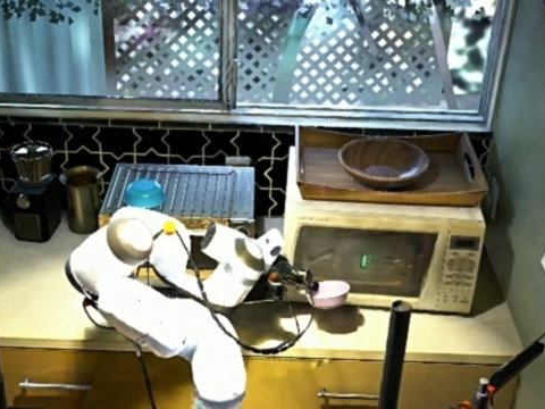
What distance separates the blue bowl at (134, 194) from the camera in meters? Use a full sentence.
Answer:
The depth of the blue bowl at (134, 194) is 2.30 m.
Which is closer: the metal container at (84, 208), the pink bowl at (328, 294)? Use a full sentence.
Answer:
Of the pink bowl at (328, 294) and the metal container at (84, 208), the one nearer the lens is the pink bowl.
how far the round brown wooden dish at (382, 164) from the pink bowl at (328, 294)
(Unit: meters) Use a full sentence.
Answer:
The round brown wooden dish at (382, 164) and the pink bowl at (328, 294) are 0.43 m apart.
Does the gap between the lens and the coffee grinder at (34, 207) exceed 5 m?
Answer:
No.
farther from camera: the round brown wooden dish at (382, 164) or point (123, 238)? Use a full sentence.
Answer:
Comparing point (123, 238) and the round brown wooden dish at (382, 164), the more distant object is the round brown wooden dish at (382, 164).
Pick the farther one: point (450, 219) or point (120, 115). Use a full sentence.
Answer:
From the camera's viewpoint, the farther of point (450, 219) and point (120, 115) is point (120, 115).
